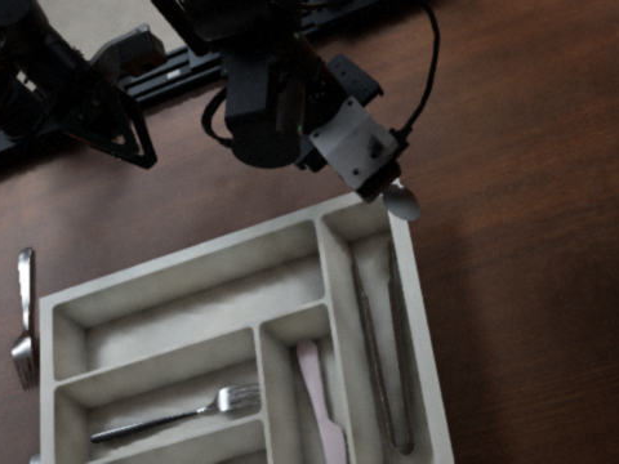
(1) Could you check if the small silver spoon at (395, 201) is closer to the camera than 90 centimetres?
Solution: No.
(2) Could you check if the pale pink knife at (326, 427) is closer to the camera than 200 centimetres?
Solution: Yes.
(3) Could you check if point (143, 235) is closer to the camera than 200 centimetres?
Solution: Yes.
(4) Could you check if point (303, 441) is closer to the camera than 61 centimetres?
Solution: No.
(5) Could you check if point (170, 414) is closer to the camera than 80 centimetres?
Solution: No.
